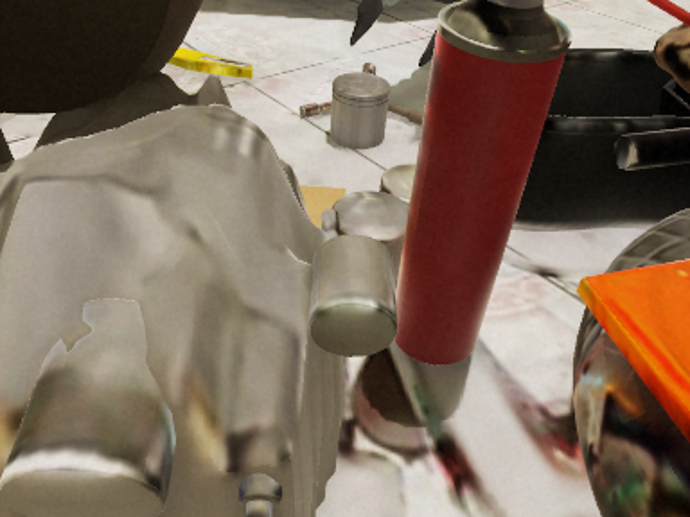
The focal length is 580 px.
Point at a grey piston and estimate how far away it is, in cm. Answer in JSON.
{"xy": [369, 106], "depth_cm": 52.8}
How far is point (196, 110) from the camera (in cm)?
27.8
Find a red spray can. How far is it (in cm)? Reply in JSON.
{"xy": [457, 182], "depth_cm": 26.9}
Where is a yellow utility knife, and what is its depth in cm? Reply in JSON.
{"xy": [189, 60], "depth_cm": 66.5}
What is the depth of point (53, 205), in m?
0.217
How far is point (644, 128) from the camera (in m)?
0.385
